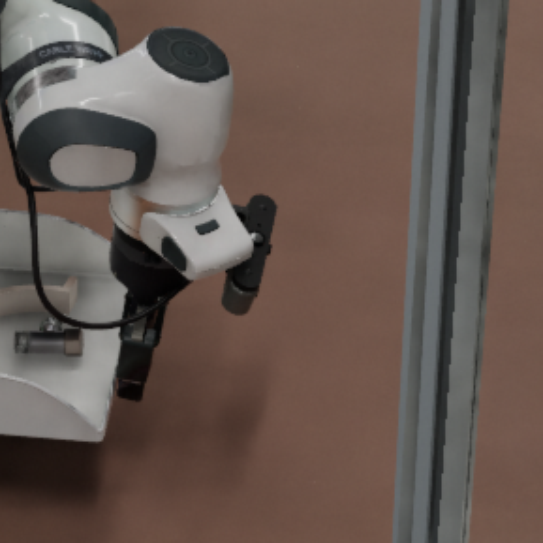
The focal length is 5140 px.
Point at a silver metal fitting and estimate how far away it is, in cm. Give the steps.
Position in the image: (31, 341)
Opposite edges: (15, 334), (84, 338)
Size in pixels = sqrt((84 - 15)^2 + (338 - 334)^2) = 69 px
True size ≈ 6.0 cm
Distance = focal length * true size / size in pixels = 5140 * 6.0 / 69 = 447.0 cm
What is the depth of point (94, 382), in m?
4.39
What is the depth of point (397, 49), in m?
5.09
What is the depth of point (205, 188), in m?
4.22
